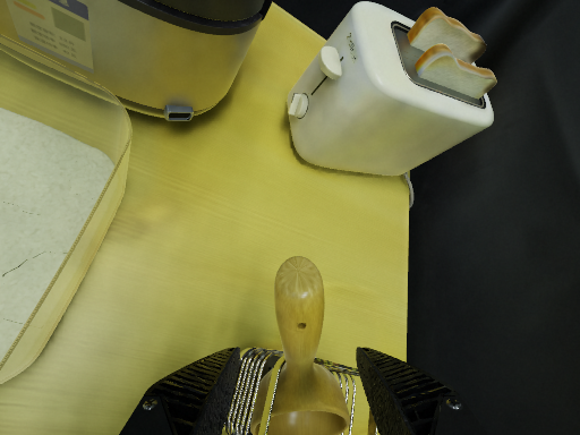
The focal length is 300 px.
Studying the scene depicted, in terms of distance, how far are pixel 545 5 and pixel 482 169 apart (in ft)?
0.912

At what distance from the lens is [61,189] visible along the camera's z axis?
0.247 metres

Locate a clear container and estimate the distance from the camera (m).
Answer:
(64, 103), 0.226 m

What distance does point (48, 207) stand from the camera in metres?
0.238

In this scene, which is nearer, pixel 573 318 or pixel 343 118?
pixel 343 118

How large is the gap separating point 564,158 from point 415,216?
10.56 inches

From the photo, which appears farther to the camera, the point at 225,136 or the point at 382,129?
the point at 225,136

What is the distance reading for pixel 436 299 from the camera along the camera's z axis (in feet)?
1.715

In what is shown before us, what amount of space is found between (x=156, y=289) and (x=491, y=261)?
487 mm

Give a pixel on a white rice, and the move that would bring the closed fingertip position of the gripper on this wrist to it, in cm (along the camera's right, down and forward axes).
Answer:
(34, 176), offset (-21.0, -10.7, 7.1)

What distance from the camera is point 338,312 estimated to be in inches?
14.88

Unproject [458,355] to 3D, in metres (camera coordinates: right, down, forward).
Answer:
(0.250, 0.205, 0.442)

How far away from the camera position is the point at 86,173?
0.259 m

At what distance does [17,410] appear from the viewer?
0.717ft

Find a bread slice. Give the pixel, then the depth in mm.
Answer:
[431,69], 321 mm

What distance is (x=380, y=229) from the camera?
1.513ft

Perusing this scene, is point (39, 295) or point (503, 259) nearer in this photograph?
point (39, 295)

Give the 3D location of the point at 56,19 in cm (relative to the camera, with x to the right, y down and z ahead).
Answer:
(-16.7, -14.1, 21.2)

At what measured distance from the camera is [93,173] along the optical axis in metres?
0.262

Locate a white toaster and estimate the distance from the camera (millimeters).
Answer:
[351,120], 332 millimeters

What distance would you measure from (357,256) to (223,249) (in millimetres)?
193
